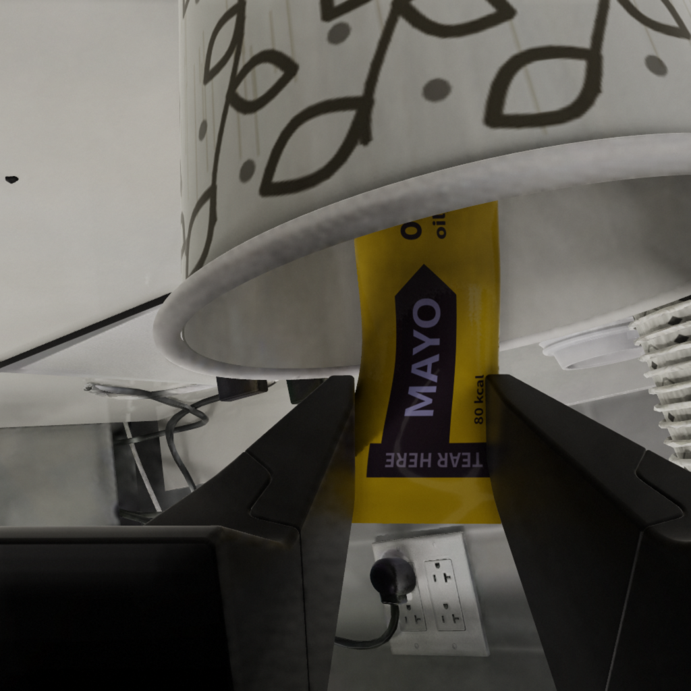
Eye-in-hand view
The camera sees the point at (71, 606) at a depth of 3.8 centimetres.
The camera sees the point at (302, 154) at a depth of 6.3 centimetres.
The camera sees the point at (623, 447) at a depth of 7.6 centimetres.
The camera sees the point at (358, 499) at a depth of 10.8 centimetres.
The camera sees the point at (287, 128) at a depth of 6.4 centimetres.
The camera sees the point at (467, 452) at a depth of 10.7 centimetres.
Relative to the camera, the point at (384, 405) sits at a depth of 10.7 centimetres.
